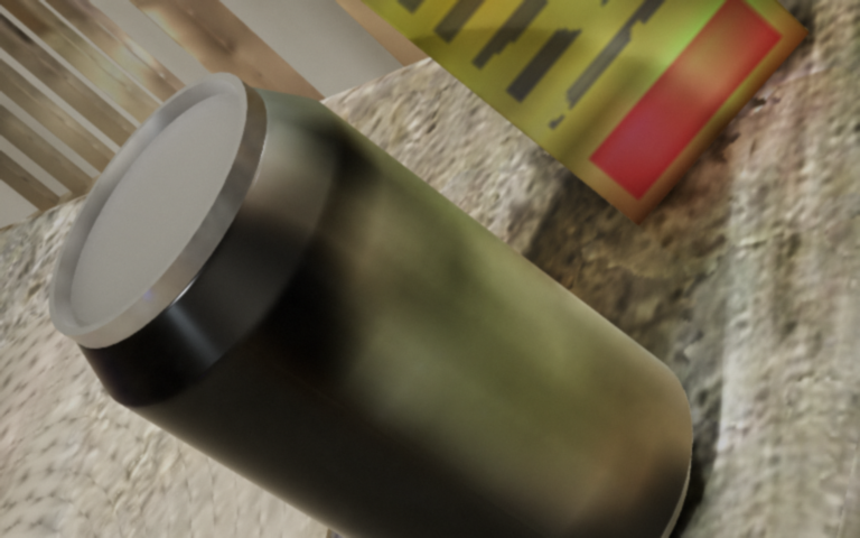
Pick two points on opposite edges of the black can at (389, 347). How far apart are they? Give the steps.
True size ≈ 6.3 cm
Endpoints: (276, 497), (483, 225)
Size in the image = √((483 - 276)² + (497 - 225)²) = 342 px
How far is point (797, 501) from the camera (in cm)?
32.6
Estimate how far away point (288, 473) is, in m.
0.310
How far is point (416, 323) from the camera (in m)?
0.301
